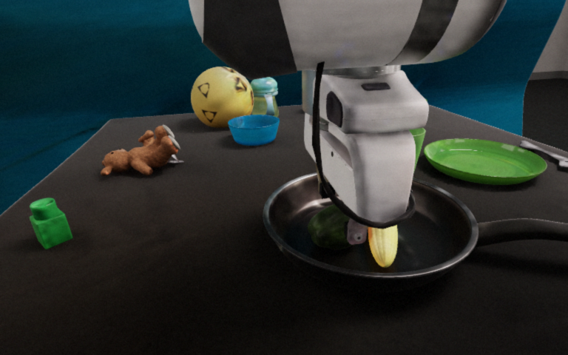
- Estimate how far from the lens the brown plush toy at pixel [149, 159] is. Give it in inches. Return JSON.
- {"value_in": 24.1}
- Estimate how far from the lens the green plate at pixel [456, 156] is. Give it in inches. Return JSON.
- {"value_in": 25.0}
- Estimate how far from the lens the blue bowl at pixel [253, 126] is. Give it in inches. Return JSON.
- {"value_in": 31.9}
